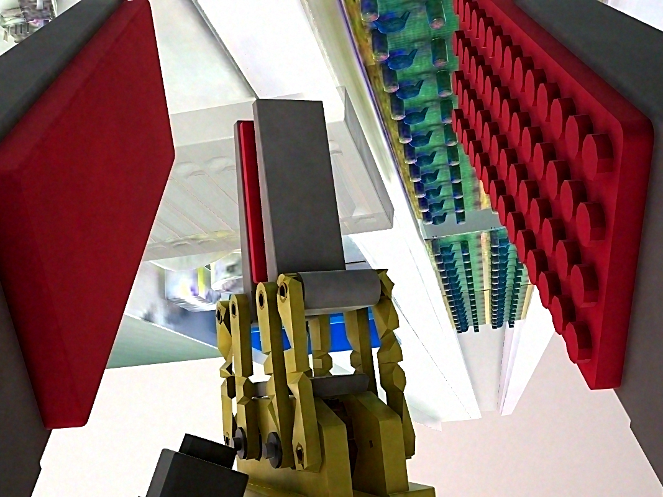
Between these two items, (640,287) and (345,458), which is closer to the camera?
(640,287)

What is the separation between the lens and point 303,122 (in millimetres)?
262

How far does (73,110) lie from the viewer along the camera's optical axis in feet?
0.211

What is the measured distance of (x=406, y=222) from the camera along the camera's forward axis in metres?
0.575

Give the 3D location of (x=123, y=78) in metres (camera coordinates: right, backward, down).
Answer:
(-0.021, -0.082, -0.017)

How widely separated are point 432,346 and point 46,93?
1.183 metres

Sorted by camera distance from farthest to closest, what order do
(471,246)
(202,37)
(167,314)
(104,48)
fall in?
(471,246) → (167,314) → (202,37) → (104,48)

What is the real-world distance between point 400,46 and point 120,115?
0.270 meters

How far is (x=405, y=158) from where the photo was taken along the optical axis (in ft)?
1.429

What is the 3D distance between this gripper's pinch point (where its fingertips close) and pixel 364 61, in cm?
24.9

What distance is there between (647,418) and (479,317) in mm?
1005

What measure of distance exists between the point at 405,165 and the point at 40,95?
0.415 meters

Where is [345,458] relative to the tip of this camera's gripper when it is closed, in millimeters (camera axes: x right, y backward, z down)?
(7, -112, 79)

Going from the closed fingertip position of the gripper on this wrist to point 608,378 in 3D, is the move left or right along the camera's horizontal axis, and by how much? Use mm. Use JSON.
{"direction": "right", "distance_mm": 24}

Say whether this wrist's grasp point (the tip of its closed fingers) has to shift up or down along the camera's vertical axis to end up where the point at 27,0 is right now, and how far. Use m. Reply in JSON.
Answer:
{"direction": "up", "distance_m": 0.057}

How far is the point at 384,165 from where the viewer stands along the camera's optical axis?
0.458 m

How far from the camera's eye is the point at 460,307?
3.053 feet

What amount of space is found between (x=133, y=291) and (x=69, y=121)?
20.58 inches

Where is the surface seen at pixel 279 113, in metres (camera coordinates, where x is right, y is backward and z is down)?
(-0.017, -0.260, -0.044)

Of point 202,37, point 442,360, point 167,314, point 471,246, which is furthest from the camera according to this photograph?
point 442,360

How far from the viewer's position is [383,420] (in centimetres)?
22.3

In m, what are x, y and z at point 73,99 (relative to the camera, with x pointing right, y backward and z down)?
(-0.021, -0.065, -0.012)

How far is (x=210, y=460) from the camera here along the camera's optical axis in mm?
238

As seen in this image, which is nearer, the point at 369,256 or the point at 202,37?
the point at 202,37

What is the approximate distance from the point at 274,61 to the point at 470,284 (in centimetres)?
51.6

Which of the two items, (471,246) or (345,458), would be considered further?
(471,246)

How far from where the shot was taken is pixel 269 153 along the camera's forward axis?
0.836 feet
